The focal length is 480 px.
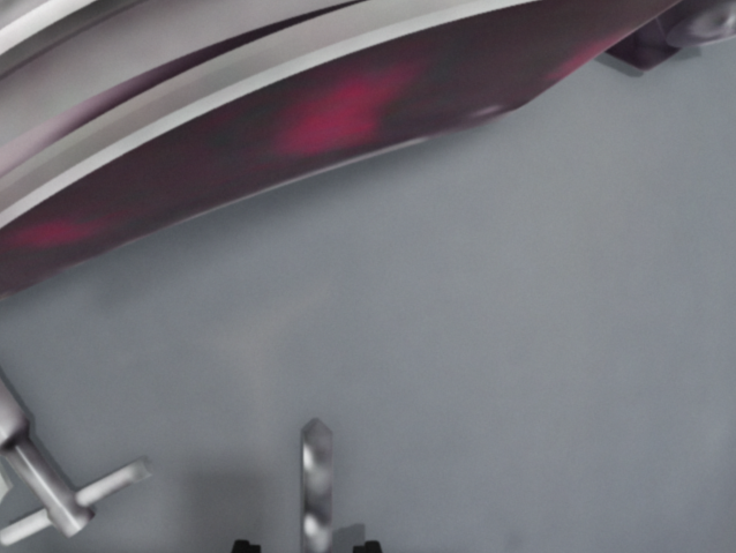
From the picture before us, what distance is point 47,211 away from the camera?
64 millimetres

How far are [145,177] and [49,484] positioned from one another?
0.340ft

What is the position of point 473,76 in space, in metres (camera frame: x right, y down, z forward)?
(0.019, -0.035, 0.079)

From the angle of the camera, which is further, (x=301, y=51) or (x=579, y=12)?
(x=579, y=12)

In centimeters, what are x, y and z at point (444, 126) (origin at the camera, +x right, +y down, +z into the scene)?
(2.0, -3.8, 11.7)

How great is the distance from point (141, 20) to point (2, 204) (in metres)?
0.02

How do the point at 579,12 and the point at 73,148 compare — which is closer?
the point at 73,148

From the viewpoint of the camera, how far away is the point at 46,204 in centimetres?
6.1

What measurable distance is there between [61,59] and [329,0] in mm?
27

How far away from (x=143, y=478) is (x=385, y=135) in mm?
112

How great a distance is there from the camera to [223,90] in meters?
0.04

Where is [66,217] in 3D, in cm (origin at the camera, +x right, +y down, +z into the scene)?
(-5.2, -1.1, 7.1)

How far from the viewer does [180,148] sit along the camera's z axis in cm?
6.4

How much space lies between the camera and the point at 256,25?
0.04 m

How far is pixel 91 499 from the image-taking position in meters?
0.11

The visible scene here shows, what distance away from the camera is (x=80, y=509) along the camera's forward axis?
0.367ft

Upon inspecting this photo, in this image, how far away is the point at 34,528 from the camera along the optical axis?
10.8cm

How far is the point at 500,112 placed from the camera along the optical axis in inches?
4.70

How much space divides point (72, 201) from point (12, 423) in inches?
3.48
